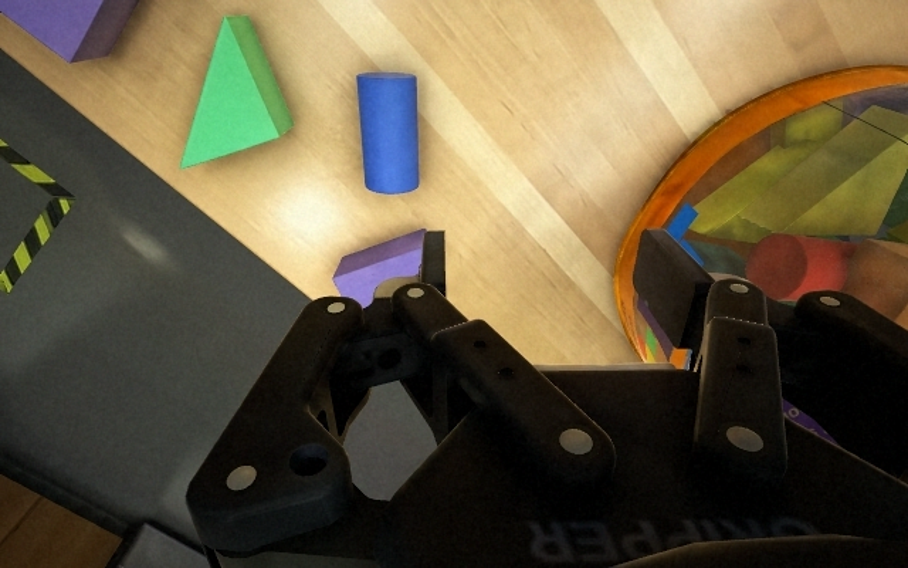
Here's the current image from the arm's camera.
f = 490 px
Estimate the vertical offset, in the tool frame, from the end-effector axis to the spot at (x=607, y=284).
Down: 13.8 centimetres
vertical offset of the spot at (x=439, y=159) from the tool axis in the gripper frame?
Down: 3.0 centimetres
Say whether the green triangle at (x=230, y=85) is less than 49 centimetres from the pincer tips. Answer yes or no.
Yes
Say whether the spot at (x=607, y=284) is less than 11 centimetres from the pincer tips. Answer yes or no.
No
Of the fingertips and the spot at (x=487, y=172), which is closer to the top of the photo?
The spot at (x=487, y=172)
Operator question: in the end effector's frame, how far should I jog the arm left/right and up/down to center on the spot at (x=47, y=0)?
Left: 26.0 centimetres; up: 7.3 centimetres
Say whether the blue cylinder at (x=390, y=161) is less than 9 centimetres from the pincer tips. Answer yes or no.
No
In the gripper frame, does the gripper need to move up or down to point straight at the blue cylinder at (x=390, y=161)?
Down
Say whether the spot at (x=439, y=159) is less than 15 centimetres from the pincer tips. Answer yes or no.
No
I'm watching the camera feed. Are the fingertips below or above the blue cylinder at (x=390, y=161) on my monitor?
Below
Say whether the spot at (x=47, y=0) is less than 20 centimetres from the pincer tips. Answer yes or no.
No
